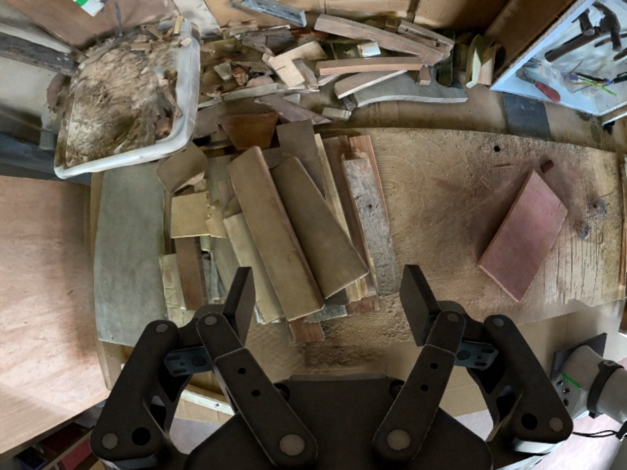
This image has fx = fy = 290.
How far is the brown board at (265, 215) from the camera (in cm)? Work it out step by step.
Physical size: about 24.8 cm
Edge pixels: (240, 155), (307, 314)
Size in pixels = sqrt((307 - 240)^2 + (314 - 155)^2) = 173 px
Depth = focal length * physical size / size in pixels = 290 * 24.8 / 173 = 41.6 cm
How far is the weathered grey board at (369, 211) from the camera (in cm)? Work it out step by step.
Physical size: about 22.9 cm
Edge pixels: (355, 159), (391, 294)
Size in pixels = sqrt((391 - 355)^2 + (294 - 159)^2) = 140 px
Depth = focal length * physical size / size in pixels = 290 * 22.9 / 140 = 47.4 cm
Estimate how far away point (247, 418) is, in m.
0.063
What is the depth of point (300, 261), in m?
0.397
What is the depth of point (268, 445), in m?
0.056
